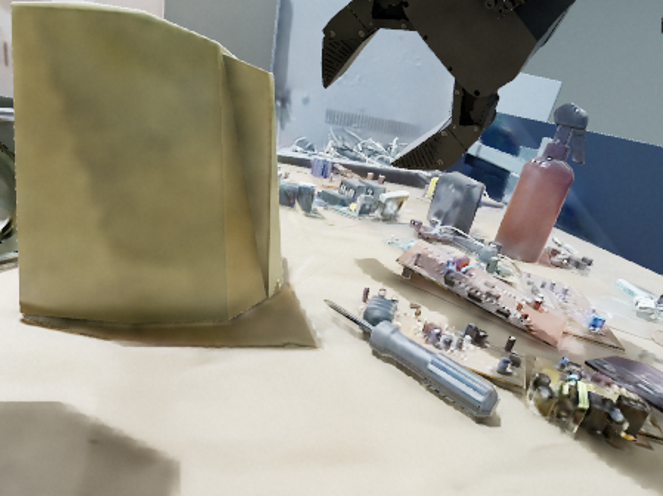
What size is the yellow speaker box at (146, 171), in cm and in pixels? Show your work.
Real size ≈ 16.1 cm
Opposite edges: (142, 10), (151, 323)
Size in the image = sqrt((151 - 142)^2 + (323 - 10)^2) = 313 px
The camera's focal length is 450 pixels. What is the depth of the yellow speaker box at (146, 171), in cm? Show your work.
Depth = focal length * real size / size in the image = 450 * 16.1 / 313 = 23.1 cm
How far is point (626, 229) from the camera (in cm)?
137.1
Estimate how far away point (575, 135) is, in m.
0.54
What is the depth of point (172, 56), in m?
0.21
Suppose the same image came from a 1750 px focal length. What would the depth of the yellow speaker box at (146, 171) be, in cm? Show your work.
Depth = focal length * real size / size in the image = 1750 * 16.1 / 313 = 90.0 cm
